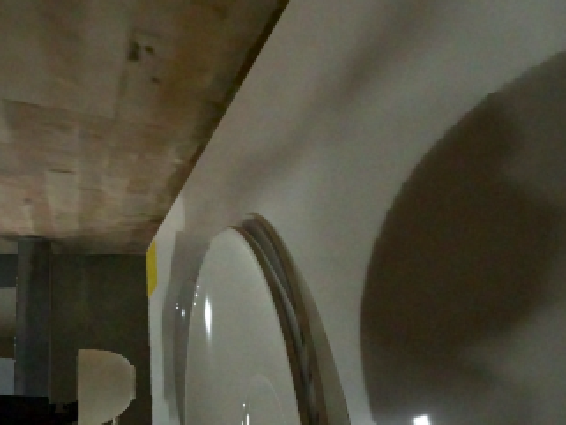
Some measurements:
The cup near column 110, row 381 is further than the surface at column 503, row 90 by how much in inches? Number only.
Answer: 17.3
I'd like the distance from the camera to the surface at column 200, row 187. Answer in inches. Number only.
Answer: 17.9
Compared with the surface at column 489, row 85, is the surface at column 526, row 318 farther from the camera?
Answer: no
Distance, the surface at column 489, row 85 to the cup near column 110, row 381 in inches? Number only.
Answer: 22.8
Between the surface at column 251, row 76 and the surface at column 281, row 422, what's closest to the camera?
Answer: surface at column 281, row 422
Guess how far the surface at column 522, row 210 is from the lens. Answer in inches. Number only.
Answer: 4.2
